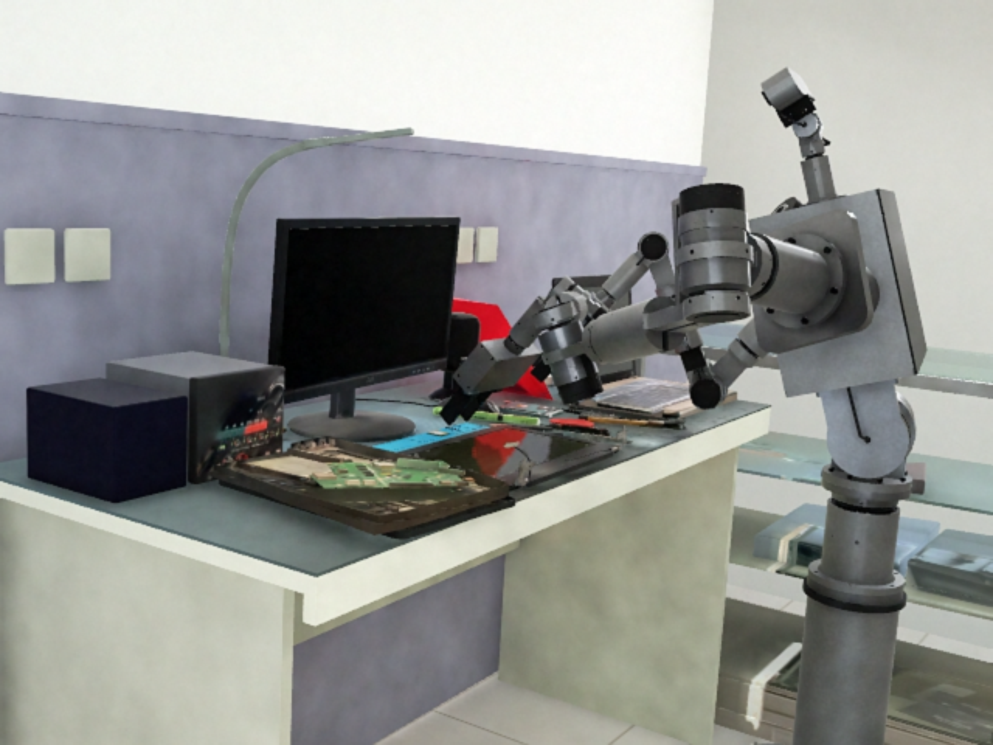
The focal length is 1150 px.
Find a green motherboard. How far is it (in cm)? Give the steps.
Location: (346, 478)
Endpoints: (312, 473), (465, 472)
Size in pixels = √((465 - 312)² + (473 - 472)²) = 153 px
Real size ≈ 21.4 cm
Distance from the camera = focal length × real size / size in pixels = 1150 × 21.4 / 153 = 160.8 cm
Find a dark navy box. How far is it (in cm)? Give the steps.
Location: (126, 458)
Endpoints: (26, 440), (187, 440)
Size in pixels = 187 - 26 = 161 px
Real size ≈ 22.3 cm
Distance from the camera = focal length × real size / size in pixels = 1150 × 22.3 / 161 = 159.3 cm
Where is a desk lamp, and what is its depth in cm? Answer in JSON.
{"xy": [325, 142], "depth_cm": 182.0}
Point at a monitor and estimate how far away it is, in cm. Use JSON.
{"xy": [354, 283], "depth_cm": 192.5}
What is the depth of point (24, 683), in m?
1.643
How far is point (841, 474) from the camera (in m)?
1.641
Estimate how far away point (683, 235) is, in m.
1.294
